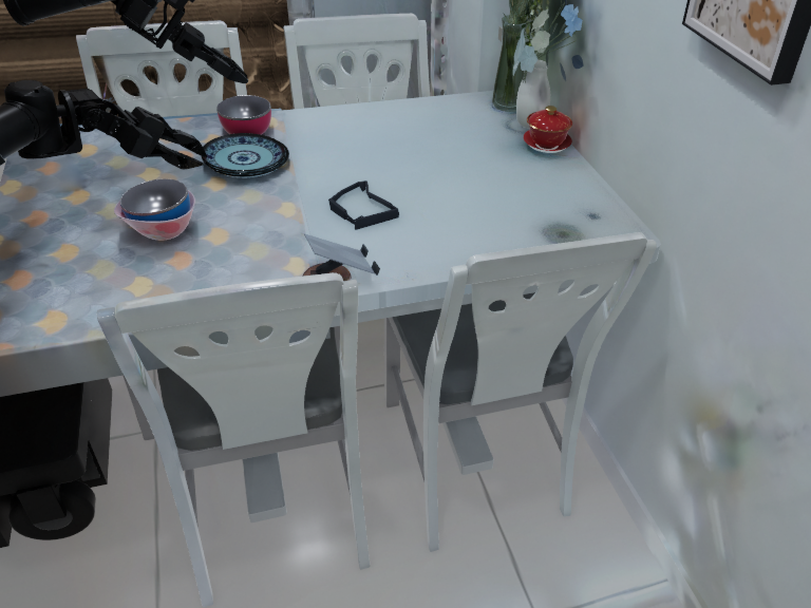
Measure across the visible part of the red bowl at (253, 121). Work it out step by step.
True span ≈ 11.9 cm
Edge pixels: (217, 113), (271, 115)
Span in pixels = sqrt((271 - 217)^2 + (115 - 113)^2) = 54 px
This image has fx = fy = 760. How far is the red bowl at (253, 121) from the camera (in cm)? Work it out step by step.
Distance = focal length * true span / span in pixels = 760 * 11.9 / 54 = 167.5 cm
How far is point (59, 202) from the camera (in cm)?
155.2
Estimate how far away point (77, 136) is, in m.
1.405
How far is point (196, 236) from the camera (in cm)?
148.8
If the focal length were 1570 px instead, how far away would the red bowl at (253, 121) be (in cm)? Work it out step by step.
Distance = focal length * true span / span in pixels = 1570 * 11.9 / 54 = 346.0 cm
